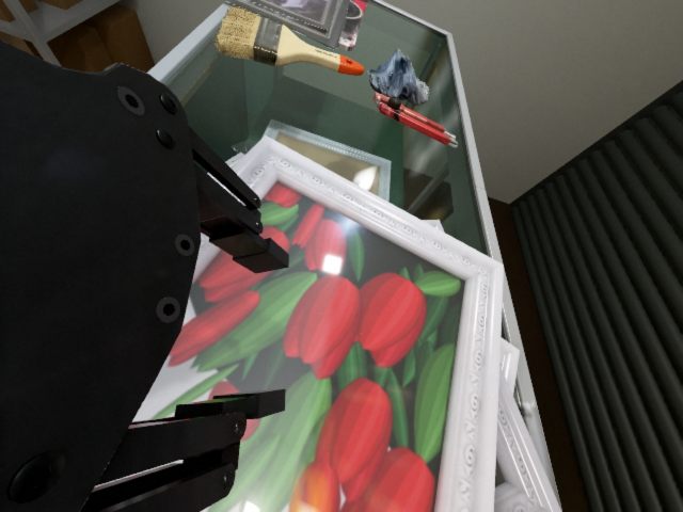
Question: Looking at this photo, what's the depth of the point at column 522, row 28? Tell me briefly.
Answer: That's 1239 mm.

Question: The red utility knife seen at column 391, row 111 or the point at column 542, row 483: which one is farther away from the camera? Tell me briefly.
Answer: The more distant is the red utility knife seen at column 391, row 111.

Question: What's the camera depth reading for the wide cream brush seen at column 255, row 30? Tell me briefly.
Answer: Close to 370 mm.

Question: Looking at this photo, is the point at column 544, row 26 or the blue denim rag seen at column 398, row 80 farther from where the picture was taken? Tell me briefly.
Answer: The point at column 544, row 26, I'd say.

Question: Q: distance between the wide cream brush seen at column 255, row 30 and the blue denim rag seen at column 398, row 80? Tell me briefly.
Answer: Roughly 239 mm in a straight line.

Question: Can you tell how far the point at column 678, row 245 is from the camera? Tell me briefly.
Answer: It's 1165 mm away.

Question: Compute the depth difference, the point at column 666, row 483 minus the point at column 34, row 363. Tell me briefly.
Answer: By about 994 mm.

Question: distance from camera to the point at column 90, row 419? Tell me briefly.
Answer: Approximately 34 mm.

